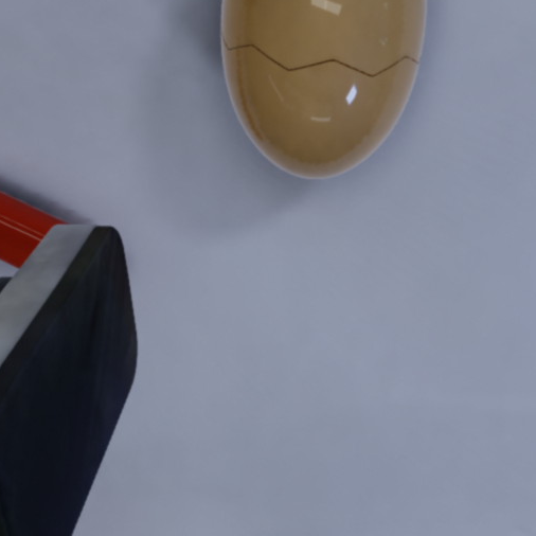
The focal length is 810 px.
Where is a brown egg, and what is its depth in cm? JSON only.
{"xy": [354, 117], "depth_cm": 16.8}
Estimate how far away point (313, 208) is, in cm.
22.5
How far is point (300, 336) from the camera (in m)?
0.246
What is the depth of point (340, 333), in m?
0.245
